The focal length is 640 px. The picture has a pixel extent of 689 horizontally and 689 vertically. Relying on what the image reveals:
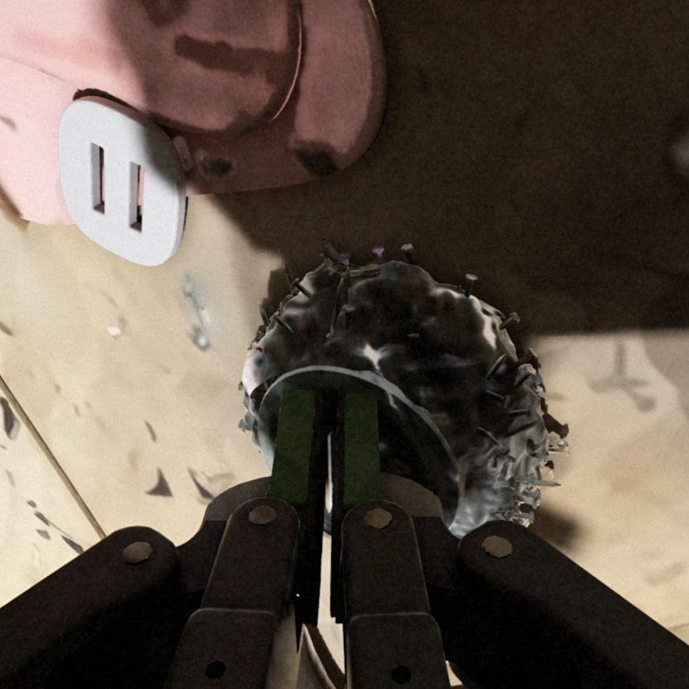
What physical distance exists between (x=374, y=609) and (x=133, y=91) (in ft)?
0.47

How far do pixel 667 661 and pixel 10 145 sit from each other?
0.22 meters

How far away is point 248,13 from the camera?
14.3cm

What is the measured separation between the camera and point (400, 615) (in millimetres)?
83

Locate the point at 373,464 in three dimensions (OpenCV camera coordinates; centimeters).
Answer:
(0.5, 2.2, 11.9)

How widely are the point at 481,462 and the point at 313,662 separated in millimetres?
141

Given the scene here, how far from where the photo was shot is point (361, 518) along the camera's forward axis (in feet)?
0.34

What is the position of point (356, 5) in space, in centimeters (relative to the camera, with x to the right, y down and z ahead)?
(0.3, -7.2, 13.5)

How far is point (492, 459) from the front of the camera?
0.490ft

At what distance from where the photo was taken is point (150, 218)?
0.601 feet

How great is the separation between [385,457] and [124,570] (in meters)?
0.07

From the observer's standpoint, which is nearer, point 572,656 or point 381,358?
point 572,656

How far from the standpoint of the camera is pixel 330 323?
15.0 centimetres

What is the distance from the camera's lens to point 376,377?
143 mm

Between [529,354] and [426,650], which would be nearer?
[426,650]

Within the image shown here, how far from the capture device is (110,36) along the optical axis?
16.3 centimetres

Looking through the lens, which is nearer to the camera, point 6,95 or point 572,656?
point 572,656

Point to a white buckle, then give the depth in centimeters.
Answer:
(114,129), 17.0 centimeters
